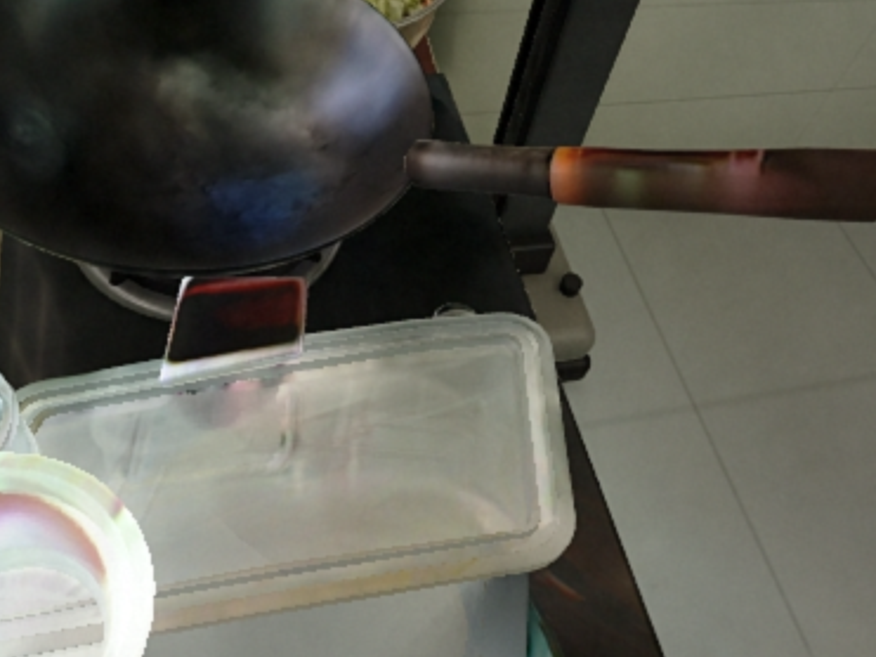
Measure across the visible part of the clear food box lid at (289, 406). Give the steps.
Physical size ~ 13.8 cm
Endpoints: (267, 276), (324, 604)
Apparent size = sqrt((324 - 267)**2 + (604 - 276)**2) = 333 px
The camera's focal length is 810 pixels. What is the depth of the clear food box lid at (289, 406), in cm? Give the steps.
Depth = focal length * physical size / apparent size = 810 * 13.8 / 333 = 33.6 cm
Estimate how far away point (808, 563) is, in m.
1.473
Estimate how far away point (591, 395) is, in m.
1.623
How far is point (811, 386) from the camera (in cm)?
170.7
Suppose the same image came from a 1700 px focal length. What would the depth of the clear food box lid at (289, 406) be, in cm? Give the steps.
Depth = focal length * physical size / apparent size = 1700 * 13.8 / 333 = 70.5 cm
